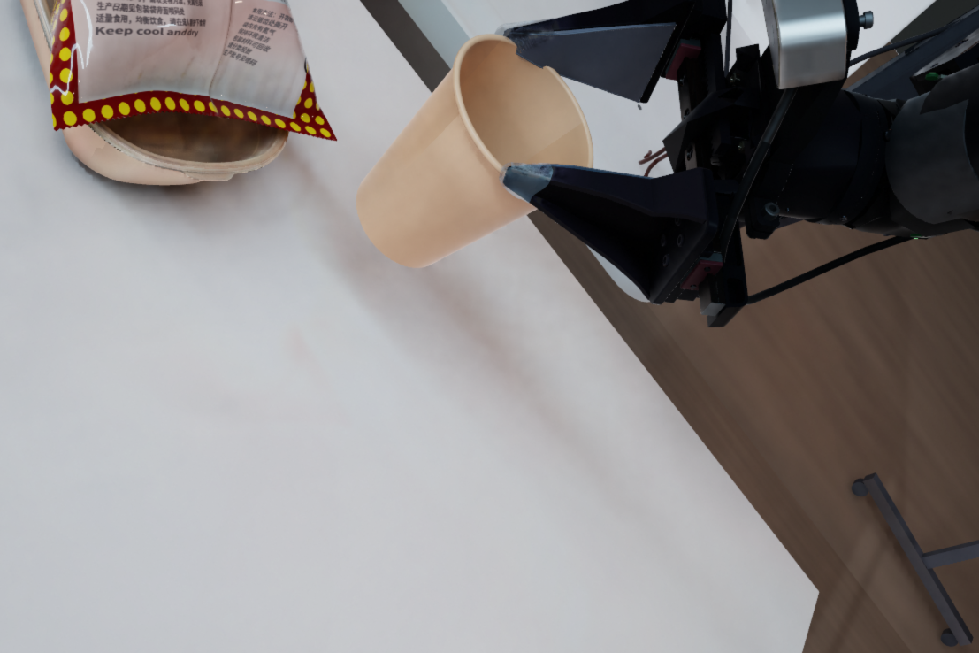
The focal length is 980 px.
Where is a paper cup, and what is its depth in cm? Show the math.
Position in the image: (518, 110)
Edges: (363, 229), (562, 79)
Apparent size = √((562 - 363)² + (229 - 79)²) = 249 px
Real size ≈ 11.2 cm
Distance = focal length · real size / apparent size = 980 · 11.2 / 249 = 44.1 cm
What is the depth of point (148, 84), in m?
0.413
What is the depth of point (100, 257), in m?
0.449
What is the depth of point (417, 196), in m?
0.425
